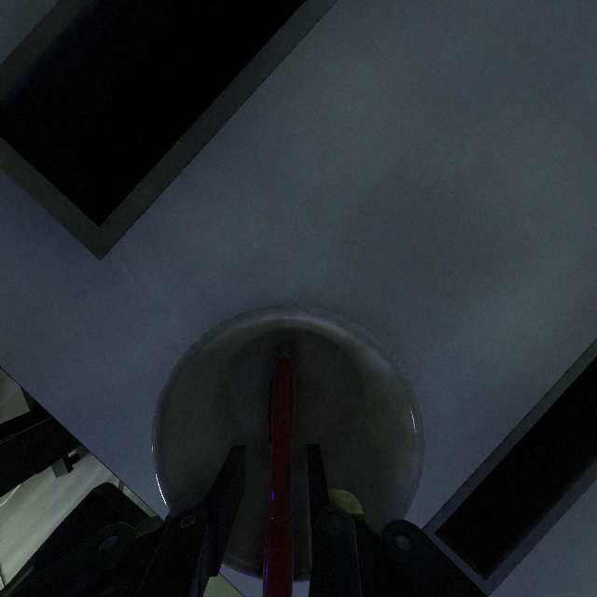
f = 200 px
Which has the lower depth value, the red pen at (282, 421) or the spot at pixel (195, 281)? The red pen at (282, 421) is closer.
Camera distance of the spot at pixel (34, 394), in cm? I'd estimate 15.6 centimetres.
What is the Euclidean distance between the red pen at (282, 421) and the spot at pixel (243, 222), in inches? Best guess: 5.5 inches.
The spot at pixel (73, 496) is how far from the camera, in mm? Its depth is about 1016 millimetres.
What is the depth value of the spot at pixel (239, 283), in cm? It's about 15.5 centimetres away.
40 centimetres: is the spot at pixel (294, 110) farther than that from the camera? no
